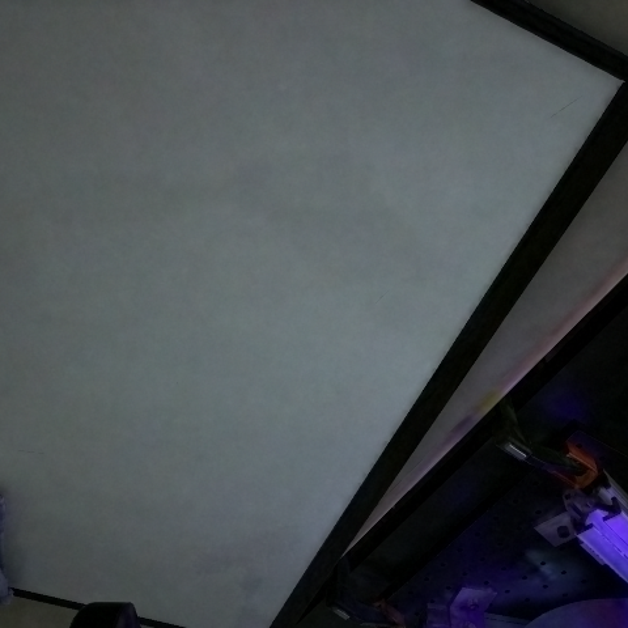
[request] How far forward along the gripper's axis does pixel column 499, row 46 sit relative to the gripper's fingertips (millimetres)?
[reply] 262 mm
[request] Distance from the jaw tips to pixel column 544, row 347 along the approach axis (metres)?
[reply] 0.282 m
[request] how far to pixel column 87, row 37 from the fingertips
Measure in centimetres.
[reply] 30.1 cm
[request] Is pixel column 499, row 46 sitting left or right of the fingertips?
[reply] right
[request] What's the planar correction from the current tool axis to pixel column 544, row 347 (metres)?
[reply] right 0.105 m, down 0.146 m
